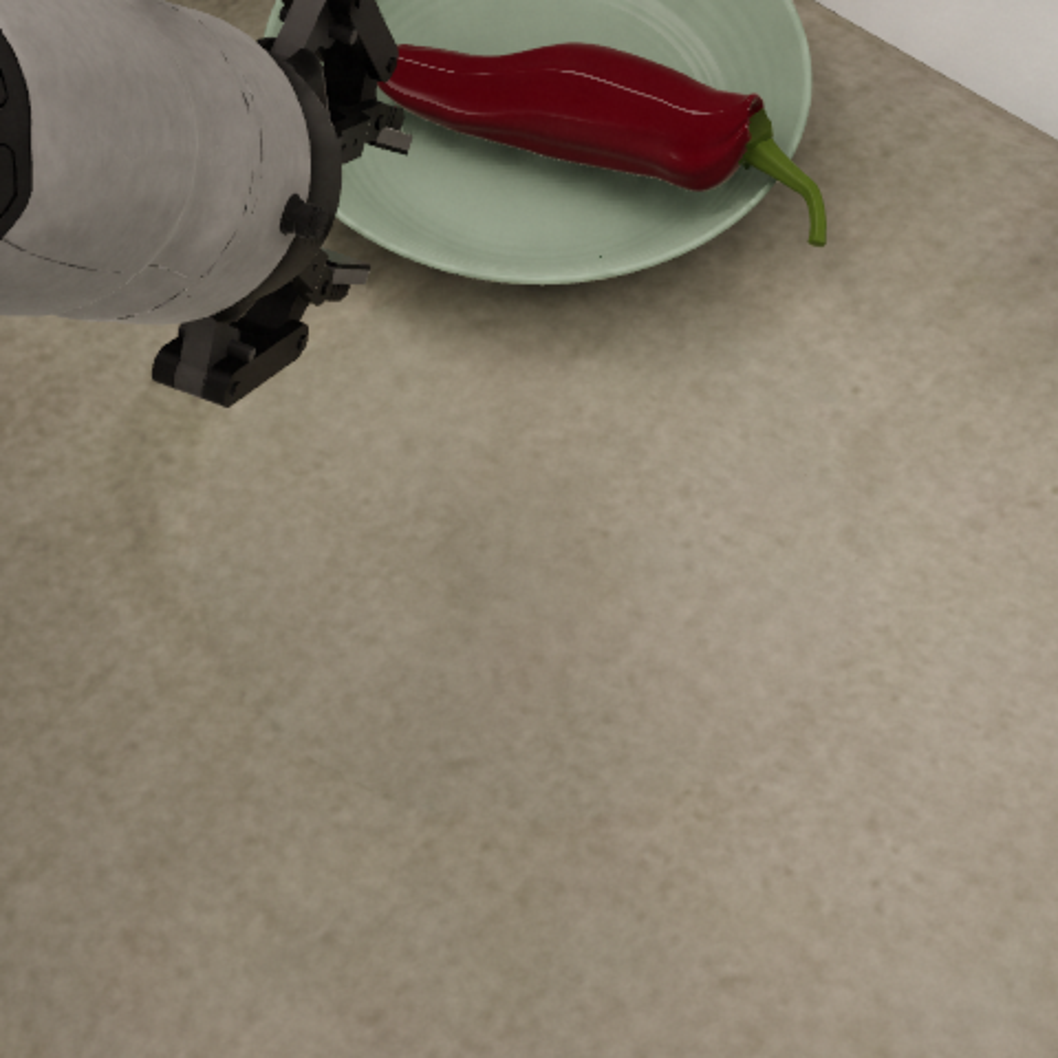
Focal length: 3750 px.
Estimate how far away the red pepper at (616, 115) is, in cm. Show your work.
Real size ≈ 4.1 cm
Edge pixels: (600, 167), (636, 55)
Apparent size = √((636 − 600)² + (167 − 55)²) = 118 px
Depth = focal length × real size ÷ apparent size = 3750 × 4.1 ÷ 118 = 130.3 cm
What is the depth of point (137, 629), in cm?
121.6
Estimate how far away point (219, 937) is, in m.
1.153
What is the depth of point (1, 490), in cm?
124.4
